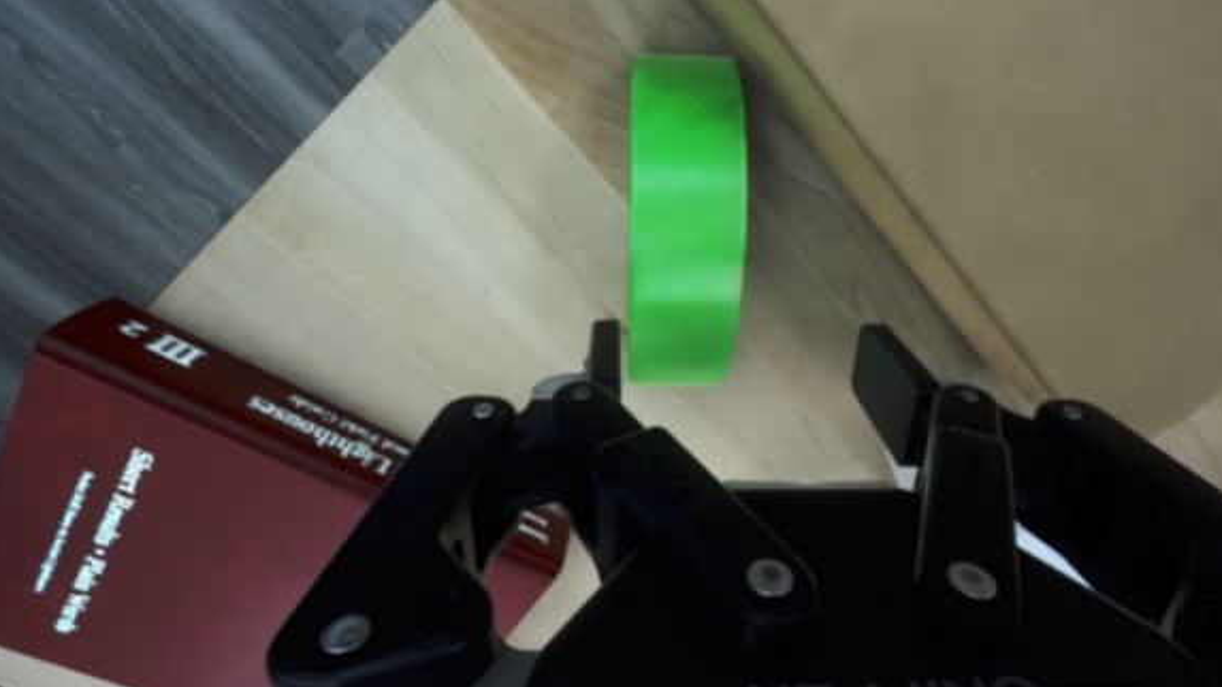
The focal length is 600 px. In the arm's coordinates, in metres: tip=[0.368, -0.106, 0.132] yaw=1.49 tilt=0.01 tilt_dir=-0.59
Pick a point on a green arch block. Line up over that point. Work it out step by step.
Green arch block: pixel (685, 210)
Where the gripper would land: (718, 292)
Gap right in the image ≈ -0.012 m
Gap up in the image ≈ 0.028 m
Image right, in the arm's axes = (cos(yaw), sin(yaw)) = (cos(1.49), sin(1.49)) = (0.081, 0.997)
Image up, in the arm's axes = (-sin(yaw), cos(yaw)) = (-0.997, 0.081)
Move = gap right * image right + gap up * image up = -0.012 * (0.081, 0.997) + 0.028 * (-0.997, 0.081) = (-0.029, -0.010) m
Goal = tip + move = (0.368, -0.106) + (-0.029, -0.010) = (0.339, -0.116) m
Length of the move = sqrt((-0.029)^2 + (-0.010)^2) = 0.031 m
Lined up before the move (within 0.02 m)? 0.031 >= 0.02, so no
